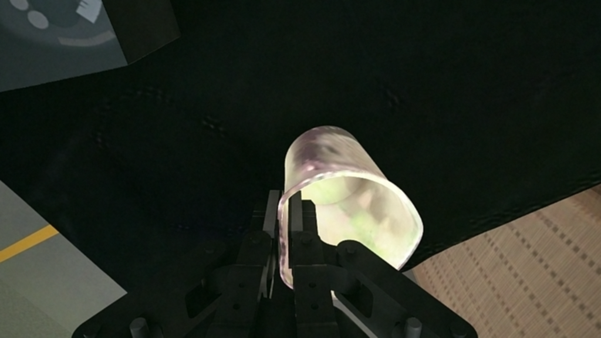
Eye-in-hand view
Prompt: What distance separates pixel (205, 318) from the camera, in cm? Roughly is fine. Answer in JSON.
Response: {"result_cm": 12}

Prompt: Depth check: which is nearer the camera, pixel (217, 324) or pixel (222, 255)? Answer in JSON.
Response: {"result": "pixel (217, 324)"}

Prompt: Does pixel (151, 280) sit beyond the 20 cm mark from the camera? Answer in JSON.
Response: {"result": false}

